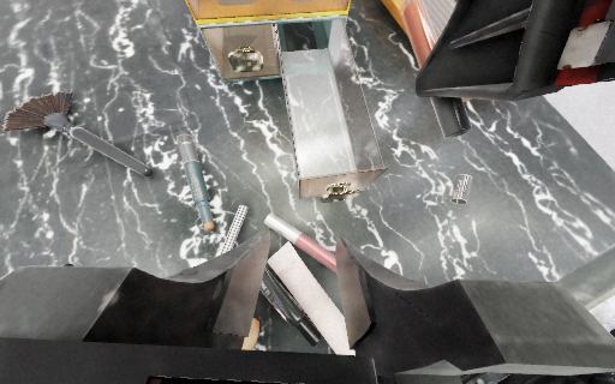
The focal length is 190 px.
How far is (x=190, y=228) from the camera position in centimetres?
21.6

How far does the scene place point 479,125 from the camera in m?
0.269

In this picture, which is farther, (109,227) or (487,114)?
(487,114)

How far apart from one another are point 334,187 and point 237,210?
11.7 centimetres

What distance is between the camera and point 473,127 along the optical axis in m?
0.267

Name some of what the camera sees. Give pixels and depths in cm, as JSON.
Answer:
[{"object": "black makeup brush", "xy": [37, 108], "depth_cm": 23.7}, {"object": "houndstooth makeup tube", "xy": [240, 215], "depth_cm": 21.2}, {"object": "drawer box", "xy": [314, 35], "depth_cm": 26.8}, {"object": "small black tube", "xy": [286, 312], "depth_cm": 18.2}, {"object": "pink cream tube", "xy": [326, 319], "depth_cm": 17.6}, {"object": "red lip gloss", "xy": [312, 249], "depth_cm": 20.0}]

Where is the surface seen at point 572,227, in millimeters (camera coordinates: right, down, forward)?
(322, 43, 233)

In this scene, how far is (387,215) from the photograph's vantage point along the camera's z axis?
0.751 ft

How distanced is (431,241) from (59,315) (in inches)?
10.54

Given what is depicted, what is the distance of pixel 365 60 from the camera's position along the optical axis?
0.962 ft

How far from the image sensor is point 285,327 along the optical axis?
194mm

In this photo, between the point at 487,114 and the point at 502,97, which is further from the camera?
the point at 487,114

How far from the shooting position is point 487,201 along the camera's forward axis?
0.783 feet

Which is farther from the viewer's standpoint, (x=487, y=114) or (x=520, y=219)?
(x=487, y=114)

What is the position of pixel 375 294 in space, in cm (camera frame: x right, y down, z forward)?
(2.7, 4.1, 7.6)

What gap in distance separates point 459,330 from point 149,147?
1.039 feet

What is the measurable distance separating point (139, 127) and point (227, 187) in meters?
0.144

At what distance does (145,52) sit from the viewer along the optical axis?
28.2cm
